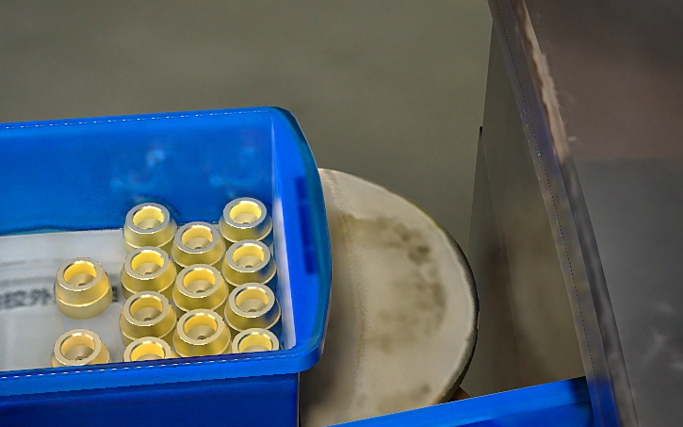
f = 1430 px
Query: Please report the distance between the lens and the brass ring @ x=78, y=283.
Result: About 1.018 m.
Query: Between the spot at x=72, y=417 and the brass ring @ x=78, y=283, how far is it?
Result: About 0.154 m.
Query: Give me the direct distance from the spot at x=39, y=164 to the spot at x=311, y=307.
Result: About 0.263 m.
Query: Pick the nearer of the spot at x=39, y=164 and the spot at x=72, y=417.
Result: The spot at x=72, y=417.
